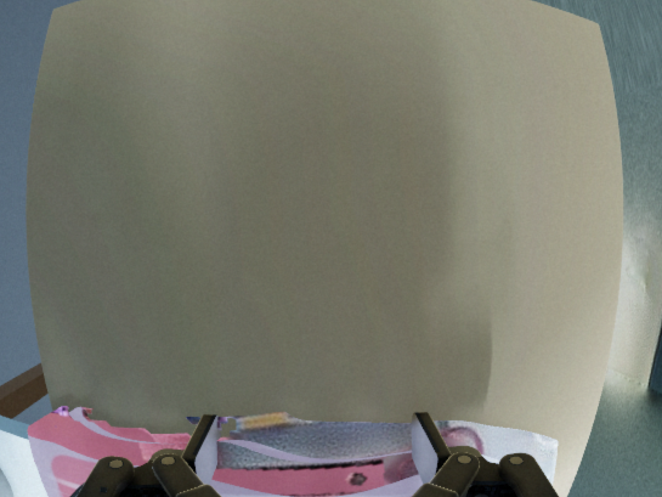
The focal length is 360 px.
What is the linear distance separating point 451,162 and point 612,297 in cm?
12.2

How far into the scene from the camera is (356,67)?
13.7cm

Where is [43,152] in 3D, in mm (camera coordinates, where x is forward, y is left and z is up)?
(129, 137, 45)

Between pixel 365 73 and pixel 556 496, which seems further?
pixel 365 73

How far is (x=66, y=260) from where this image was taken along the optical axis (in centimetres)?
13.5

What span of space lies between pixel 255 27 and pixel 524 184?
13.7cm

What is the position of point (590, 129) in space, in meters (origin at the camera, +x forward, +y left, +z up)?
(0.146, -0.135, 0.059)

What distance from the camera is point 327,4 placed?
0.437ft

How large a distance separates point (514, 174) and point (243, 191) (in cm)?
11.7

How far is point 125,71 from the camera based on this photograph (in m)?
0.129

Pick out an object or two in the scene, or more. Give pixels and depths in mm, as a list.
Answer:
- brown cardboard box (446, 148): 142 mm

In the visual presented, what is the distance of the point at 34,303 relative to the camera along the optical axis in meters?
0.135

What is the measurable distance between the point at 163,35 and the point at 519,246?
186mm

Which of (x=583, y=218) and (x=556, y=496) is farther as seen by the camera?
(x=583, y=218)

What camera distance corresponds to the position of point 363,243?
14.3 cm

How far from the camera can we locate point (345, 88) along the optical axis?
137mm

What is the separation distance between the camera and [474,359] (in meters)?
0.151
